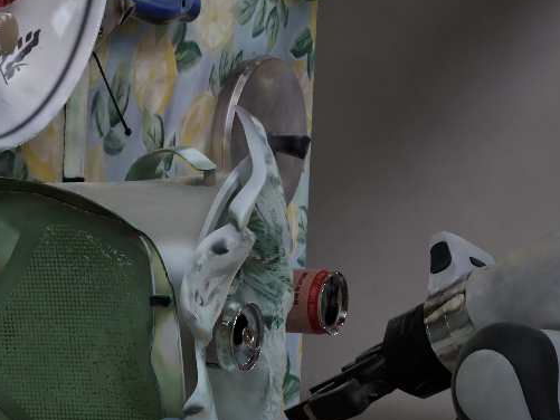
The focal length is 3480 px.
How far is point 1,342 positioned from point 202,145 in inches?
17.86

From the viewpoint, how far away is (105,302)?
2604 millimetres

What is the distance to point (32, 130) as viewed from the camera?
2639mm

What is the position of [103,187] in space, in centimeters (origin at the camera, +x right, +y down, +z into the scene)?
(-13.6, -1.8, 268.4)

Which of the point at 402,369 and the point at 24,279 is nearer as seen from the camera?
the point at 24,279

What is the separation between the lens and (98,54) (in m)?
2.87

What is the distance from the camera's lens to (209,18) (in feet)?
9.96

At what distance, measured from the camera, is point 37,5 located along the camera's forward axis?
106.55 inches

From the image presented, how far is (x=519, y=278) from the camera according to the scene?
290.2cm

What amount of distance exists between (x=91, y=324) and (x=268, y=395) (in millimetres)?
195

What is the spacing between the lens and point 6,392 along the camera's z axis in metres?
2.65

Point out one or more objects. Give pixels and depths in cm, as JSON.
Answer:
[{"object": "pale green bag", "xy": [224, 413], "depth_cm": 276.4}]

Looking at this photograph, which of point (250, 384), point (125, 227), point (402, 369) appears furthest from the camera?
point (402, 369)

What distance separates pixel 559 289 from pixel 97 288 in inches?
18.09

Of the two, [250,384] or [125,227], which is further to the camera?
[250,384]

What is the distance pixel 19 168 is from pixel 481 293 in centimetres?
42.3

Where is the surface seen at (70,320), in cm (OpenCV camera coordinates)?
(-15.8, 8.3, 261.9)

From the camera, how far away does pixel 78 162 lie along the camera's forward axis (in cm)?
283.5
